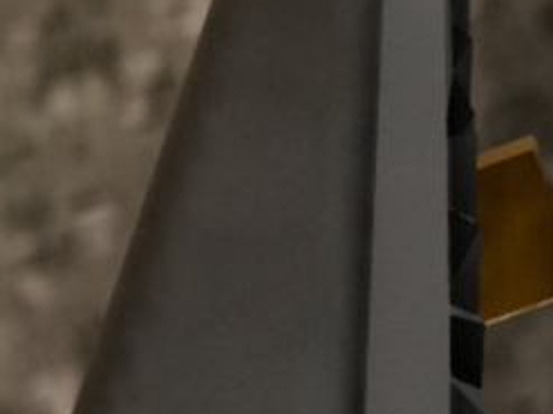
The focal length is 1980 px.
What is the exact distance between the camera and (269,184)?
5.2 centimetres

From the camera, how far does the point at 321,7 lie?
6.1 centimetres

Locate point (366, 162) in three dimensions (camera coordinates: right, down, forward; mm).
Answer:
(2, -1, 55)

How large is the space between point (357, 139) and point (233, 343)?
0.42 inches

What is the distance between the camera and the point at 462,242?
56mm

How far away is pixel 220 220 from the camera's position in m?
0.051

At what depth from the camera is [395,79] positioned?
0.059 m

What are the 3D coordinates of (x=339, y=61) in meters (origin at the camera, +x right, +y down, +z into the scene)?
(0.002, -0.004, 0.058)

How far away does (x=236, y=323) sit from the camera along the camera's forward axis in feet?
0.154

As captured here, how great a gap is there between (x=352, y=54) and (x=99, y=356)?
0.052 ft

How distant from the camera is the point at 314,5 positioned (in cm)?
6.1

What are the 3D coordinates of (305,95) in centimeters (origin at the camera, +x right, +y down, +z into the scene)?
(0.1, -0.3, 5.6)

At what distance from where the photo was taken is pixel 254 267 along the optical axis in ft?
0.161

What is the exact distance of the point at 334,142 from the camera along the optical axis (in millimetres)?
54
